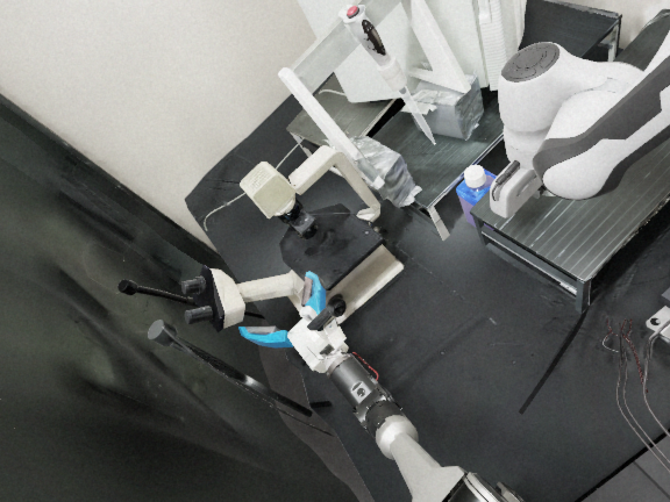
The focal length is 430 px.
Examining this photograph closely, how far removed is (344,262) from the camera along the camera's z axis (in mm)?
923

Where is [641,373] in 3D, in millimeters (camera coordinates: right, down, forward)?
(527, 211, 766)

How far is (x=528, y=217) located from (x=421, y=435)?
47.3cm

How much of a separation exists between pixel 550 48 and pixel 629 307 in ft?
1.738

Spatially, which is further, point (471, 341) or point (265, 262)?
point (265, 262)

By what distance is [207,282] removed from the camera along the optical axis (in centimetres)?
85.9

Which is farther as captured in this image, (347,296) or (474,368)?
(347,296)

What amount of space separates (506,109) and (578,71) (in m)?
0.093

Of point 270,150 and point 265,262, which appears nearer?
point 265,262

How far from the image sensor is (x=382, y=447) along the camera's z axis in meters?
0.597

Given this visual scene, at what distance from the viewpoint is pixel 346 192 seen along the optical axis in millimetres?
1261

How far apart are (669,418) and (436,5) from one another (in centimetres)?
82.8

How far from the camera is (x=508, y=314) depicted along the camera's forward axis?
0.912 meters

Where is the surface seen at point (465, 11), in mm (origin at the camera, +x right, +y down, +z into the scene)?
(244, -450, 822)

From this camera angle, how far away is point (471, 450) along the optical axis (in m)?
0.825

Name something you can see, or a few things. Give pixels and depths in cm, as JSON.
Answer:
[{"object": "white pipette", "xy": [353, 13], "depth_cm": 68.9}, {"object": "grey box", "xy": [372, 170], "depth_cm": 83.8}, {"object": "beige microscope", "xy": [316, 244], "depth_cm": 97.7}]

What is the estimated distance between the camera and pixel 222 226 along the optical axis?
1422mm

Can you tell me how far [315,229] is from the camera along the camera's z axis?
0.889 m
